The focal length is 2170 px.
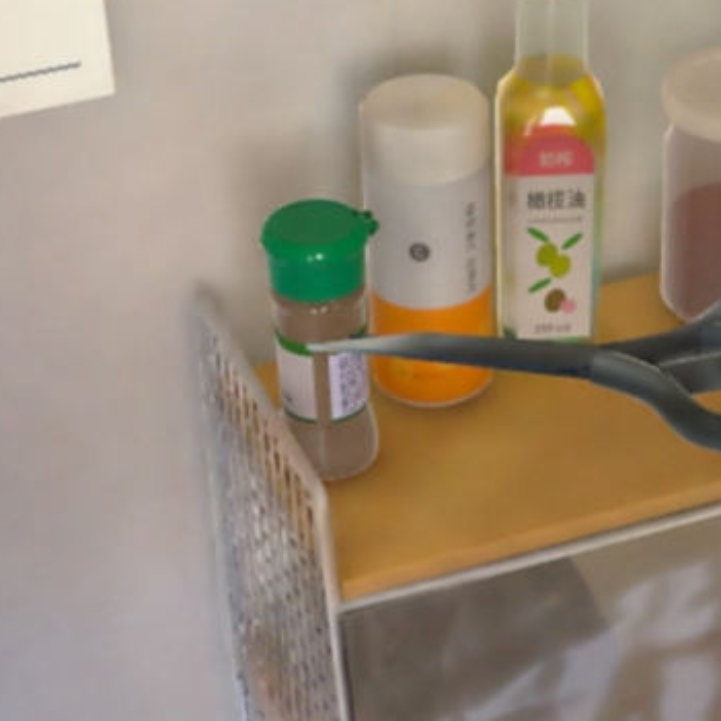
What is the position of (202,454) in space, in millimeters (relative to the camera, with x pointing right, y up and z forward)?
(-71, -42, 976)

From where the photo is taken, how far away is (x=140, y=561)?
0.995 m

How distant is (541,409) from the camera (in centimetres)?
90.6

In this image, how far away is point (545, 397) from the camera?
913mm

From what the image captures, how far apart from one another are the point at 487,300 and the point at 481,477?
7.6 cm

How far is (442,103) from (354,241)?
7.5cm

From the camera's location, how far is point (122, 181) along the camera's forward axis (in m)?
0.892

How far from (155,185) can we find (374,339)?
0.219 metres

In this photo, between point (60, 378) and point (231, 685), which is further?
point (231, 685)

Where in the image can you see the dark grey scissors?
[668, 364]

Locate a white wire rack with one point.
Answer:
(604, 477)

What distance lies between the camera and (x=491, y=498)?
0.858 meters

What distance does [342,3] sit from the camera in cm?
88.4

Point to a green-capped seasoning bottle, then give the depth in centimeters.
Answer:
[325,255], 81.1 centimeters

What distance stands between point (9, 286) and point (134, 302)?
5.5 centimetres

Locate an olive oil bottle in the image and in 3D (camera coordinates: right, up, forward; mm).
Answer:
[563,243], at (83, 48, 890)

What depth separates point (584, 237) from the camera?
2.914ft

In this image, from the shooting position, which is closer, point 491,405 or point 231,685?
point 491,405

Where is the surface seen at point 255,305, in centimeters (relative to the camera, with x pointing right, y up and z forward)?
(-4.5, 2.4, 94.5)

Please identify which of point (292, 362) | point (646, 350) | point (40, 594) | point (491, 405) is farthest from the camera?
point (40, 594)

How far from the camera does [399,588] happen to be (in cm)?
82.8
